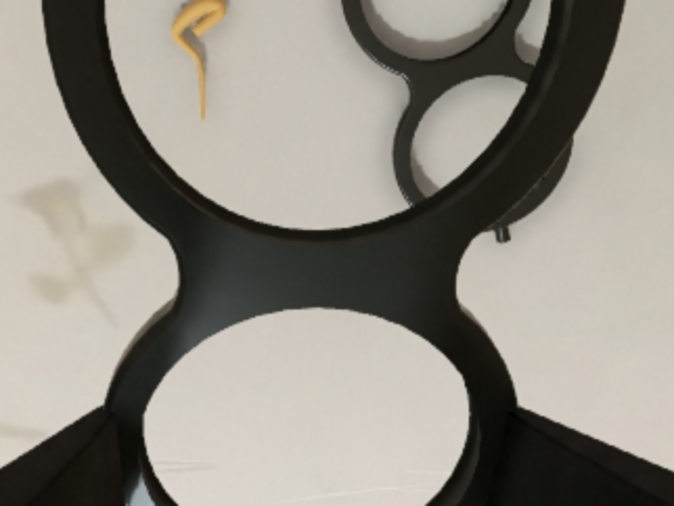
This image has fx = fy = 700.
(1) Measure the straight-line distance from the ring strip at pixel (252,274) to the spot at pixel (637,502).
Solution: About 4.4cm.
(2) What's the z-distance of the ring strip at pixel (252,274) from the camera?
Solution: About 7.9cm.
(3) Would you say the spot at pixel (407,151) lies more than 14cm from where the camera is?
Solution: Yes.
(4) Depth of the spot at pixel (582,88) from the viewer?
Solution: About 7.6cm.
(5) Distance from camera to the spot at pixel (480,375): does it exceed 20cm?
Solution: No.
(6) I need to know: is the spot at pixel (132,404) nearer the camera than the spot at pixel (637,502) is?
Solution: No.
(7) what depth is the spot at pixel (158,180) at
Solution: About 7.4cm.
